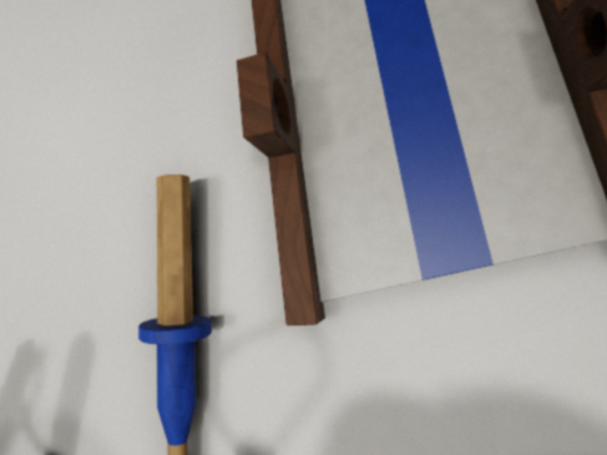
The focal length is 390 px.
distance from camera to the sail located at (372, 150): 12.5 cm
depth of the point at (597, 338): 11.6 cm
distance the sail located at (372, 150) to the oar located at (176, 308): 7.9 cm
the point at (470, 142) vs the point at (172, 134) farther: the point at (172, 134)
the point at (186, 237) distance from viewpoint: 12.5 cm
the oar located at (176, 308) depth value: 12.2 cm
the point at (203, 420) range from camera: 13.5 cm
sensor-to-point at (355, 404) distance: 12.6 cm
